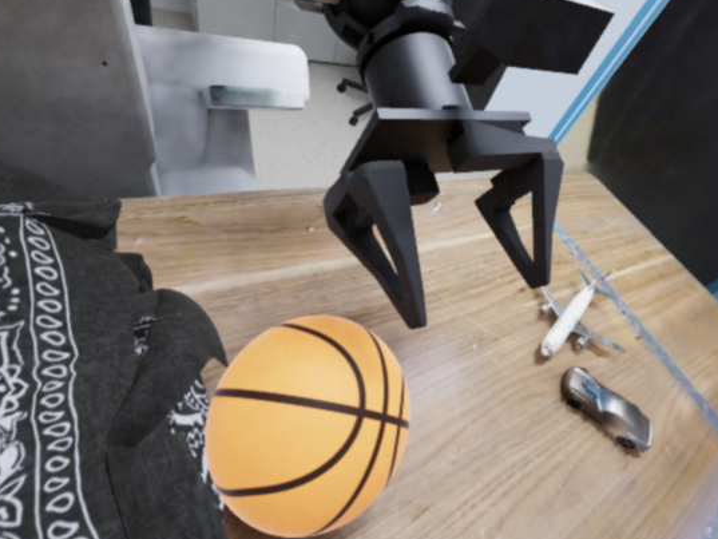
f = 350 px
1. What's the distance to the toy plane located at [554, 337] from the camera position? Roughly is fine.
Approximately 0.36 m.
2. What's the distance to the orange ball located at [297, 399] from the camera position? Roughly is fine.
Approximately 0.17 m.
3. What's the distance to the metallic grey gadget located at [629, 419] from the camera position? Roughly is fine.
Approximately 0.33 m.
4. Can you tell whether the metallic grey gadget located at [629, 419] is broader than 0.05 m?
No
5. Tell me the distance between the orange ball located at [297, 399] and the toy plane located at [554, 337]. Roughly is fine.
Just about 0.28 m.
